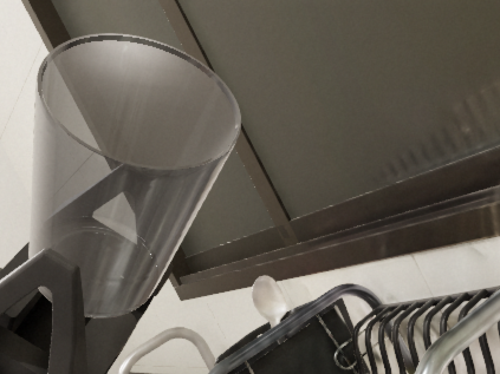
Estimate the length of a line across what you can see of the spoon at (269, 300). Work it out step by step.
Actual size ~ 6.0 cm
Edge pixels: (255, 279), (281, 318)
Size in the image = sqrt((281 - 255)**2 + (318 - 279)**2) = 47 px
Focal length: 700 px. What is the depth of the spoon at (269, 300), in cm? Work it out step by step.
Depth = focal length * actual size / size in the image = 700 * 6.0 / 47 = 89.4 cm
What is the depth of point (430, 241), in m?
0.79
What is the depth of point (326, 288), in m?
1.01
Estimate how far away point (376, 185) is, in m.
0.89
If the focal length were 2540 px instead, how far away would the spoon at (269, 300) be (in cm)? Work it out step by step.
Depth = focal length * actual size / size in the image = 2540 * 6.0 / 47 = 324.3 cm
